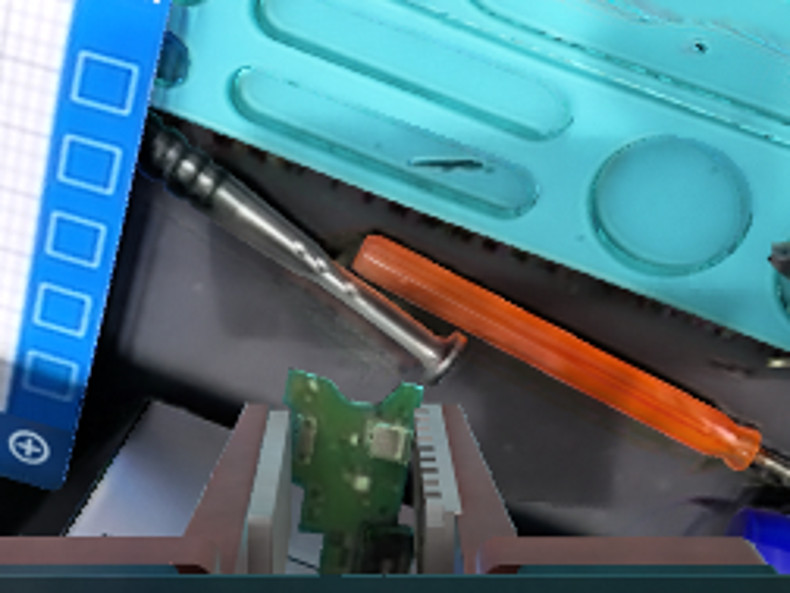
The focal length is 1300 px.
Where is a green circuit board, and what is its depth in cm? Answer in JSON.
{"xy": [343, 506], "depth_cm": 19.2}
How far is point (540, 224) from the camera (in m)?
0.27
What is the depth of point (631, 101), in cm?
25.8
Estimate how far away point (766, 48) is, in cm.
25.2
